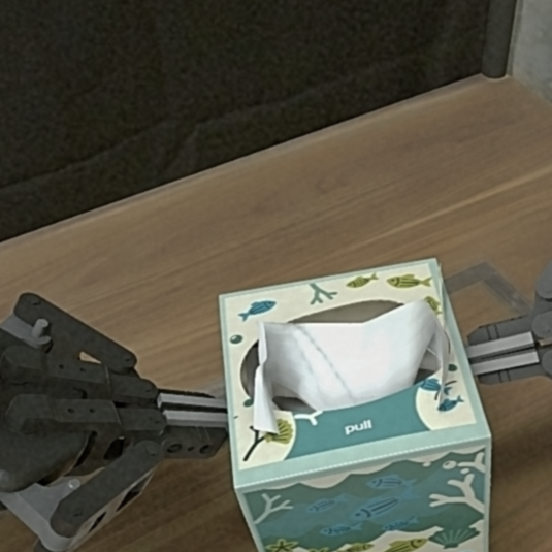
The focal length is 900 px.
The distance between the camera and the white tissue near <294, 354> comes out to 40.2 cm.
Judging by eye, the surface at <551, 252> is 77.4 cm from the camera.
Weighing the surface at <31, 160> against the surface at <272, 377> for camera distance, the nearer is the surface at <272, 377>.
